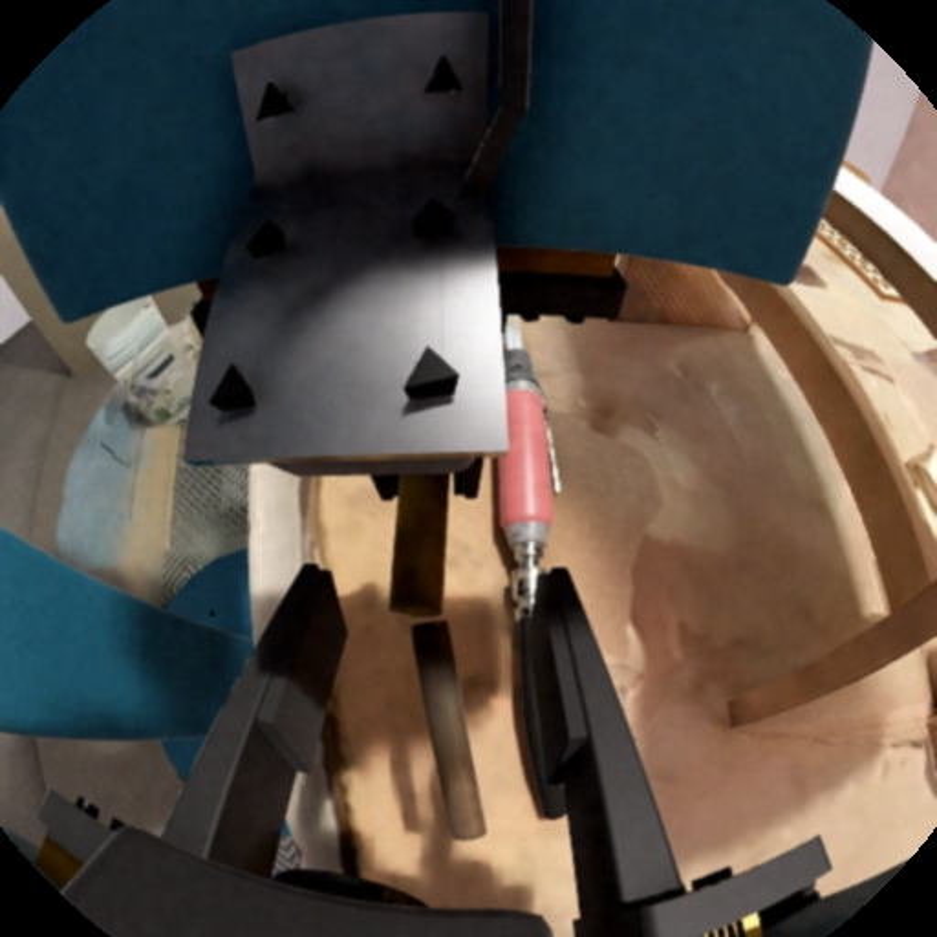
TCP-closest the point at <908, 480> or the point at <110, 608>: point at <908, 480>
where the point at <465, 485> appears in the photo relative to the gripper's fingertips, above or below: above
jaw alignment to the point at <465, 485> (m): 0.007 right, then 0.014 up
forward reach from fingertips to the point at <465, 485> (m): 0.035
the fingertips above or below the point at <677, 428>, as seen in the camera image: below
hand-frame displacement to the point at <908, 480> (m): 0.232 right, then 0.012 up, then 0.036 forward
